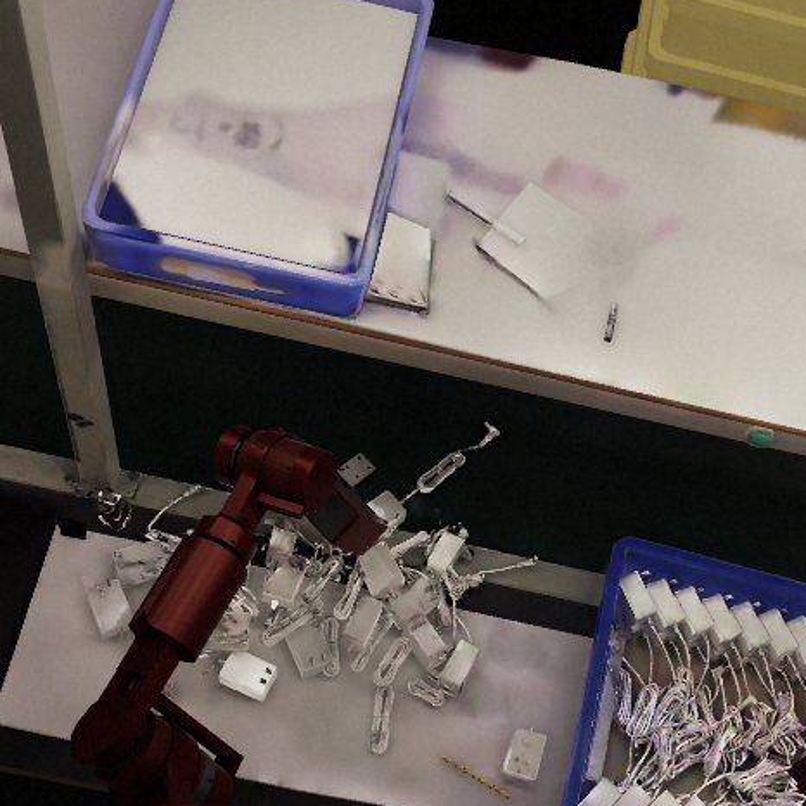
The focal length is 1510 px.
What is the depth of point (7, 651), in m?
1.601
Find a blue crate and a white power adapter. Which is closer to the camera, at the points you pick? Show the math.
Blue crate: pixel (289, 279), depth ≈ 132.3 cm
White power adapter: pixel (384, 500), depth ≈ 172.9 cm
Depths: 132.3 < 172.9
Closer to the camera: blue crate
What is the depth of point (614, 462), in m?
1.841
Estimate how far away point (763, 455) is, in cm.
188.7
